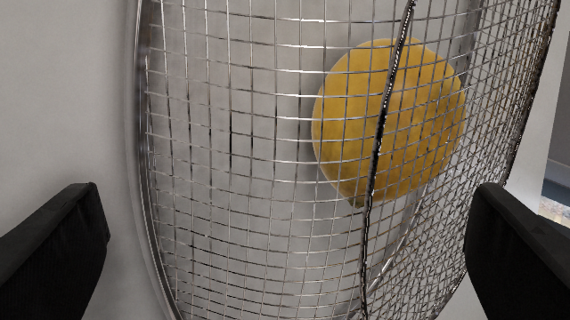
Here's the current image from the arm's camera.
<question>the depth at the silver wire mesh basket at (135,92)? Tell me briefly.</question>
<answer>149 millimetres or so.</answer>
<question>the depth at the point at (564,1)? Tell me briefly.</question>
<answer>400 millimetres or so.</answer>
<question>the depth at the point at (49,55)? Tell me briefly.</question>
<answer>136 millimetres or so.</answer>
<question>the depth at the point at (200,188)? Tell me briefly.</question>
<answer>193 millimetres or so.</answer>
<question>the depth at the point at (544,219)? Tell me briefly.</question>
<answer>1228 millimetres or so.</answer>
